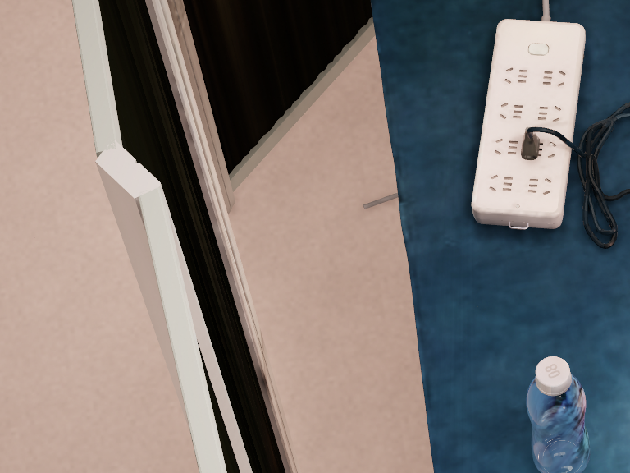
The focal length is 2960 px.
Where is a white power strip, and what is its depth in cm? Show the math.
Pixel: (553, 61)
Endpoints: (484, 115), (574, 127)
Size in pixels = sqrt((574 - 484)^2 + (127 - 115)^2) = 91 px
Physical size ≈ 9.0 cm
Depth = focal length * physical size / size in pixels = 2960 * 9.0 / 91 = 292.7 cm
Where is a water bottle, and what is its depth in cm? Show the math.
Pixel: (565, 437)
Endpoints: (532, 430), (584, 425)
Size in pixels = sqrt((584 - 532)^2 + (430 - 425)^2) = 52 px
Physical size ≈ 4.8 cm
Depth = focal length * physical size / size in pixels = 2960 * 4.8 / 52 = 273.2 cm
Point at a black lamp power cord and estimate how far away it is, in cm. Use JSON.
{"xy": [590, 177], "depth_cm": 290.3}
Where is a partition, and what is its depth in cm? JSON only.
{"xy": [207, 87], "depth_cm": 359.3}
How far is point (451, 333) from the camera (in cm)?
284.7
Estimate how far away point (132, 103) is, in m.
2.060
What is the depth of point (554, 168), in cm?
289.2
